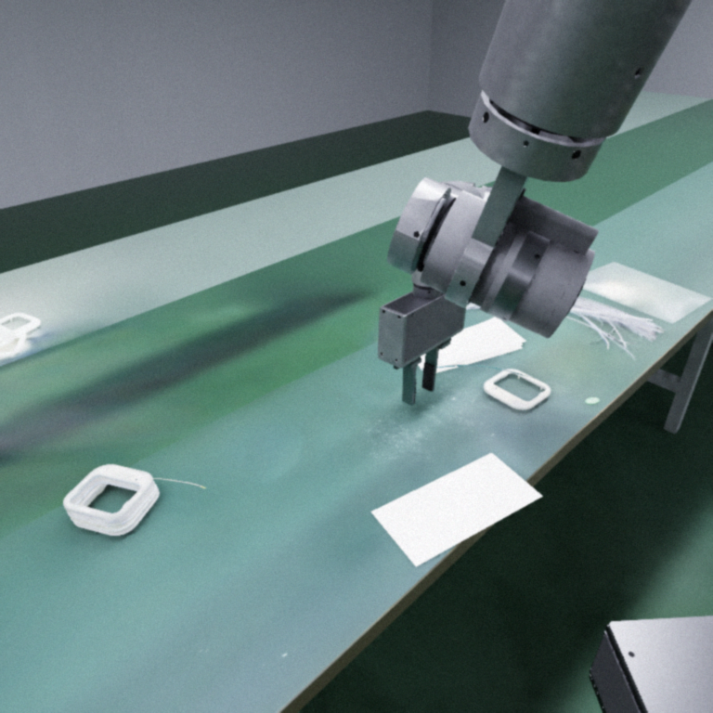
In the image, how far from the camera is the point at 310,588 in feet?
2.23

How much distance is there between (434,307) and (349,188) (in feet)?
3.95

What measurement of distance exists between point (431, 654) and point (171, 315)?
1005 mm

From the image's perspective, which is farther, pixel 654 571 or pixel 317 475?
pixel 654 571

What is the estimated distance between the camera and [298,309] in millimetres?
1245

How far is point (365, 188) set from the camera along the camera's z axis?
192.9 centimetres

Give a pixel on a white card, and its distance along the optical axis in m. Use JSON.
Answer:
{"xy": [453, 499], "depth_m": 0.786}

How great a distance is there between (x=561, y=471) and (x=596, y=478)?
0.11 m

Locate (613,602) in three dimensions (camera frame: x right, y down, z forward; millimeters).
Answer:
(668, 639, 1515)

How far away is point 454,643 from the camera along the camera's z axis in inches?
56.27

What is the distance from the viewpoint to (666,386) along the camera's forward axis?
2.01 meters

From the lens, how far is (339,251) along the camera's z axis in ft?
4.93

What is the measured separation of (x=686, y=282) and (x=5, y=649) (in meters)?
1.40

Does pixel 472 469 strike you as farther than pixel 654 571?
No

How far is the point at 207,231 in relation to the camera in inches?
64.30

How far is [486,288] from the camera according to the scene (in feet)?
1.48

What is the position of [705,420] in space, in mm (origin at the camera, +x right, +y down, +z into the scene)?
(1265, 231, 2114)

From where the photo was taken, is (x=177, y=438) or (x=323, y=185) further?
(x=323, y=185)
